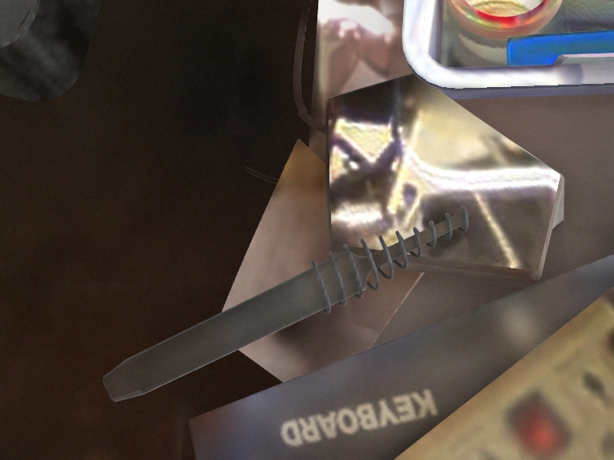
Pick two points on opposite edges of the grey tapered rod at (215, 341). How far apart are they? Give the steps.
True size: about 1.7 cm
Opposite edges: (205, 320), (223, 356)
Size in pixels = sqrt((223 - 205)^2 + (356 - 320)^2) = 40 px
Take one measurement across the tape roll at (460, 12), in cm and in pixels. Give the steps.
True size: about 4.2 cm
Opposite edges: (455, 19), (550, 19)
Size in pixels = 550 - 455 = 95 px
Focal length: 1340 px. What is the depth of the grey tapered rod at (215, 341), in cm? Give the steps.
Depth = focal length * true size / size in pixels = 1340 * 1.7 / 40 = 57.0 cm
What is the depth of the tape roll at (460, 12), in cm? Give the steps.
Depth = focal length * true size / size in pixels = 1340 * 4.2 / 95 = 59.2 cm
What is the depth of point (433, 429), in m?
0.537
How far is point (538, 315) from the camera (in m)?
0.566
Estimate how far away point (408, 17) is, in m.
0.561
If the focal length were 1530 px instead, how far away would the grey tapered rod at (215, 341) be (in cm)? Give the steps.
Depth = focal length * true size / size in pixels = 1530 * 1.7 / 40 = 65.0 cm
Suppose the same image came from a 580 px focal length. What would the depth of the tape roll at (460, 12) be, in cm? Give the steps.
Depth = focal length * true size / size in pixels = 580 * 4.2 / 95 = 25.6 cm
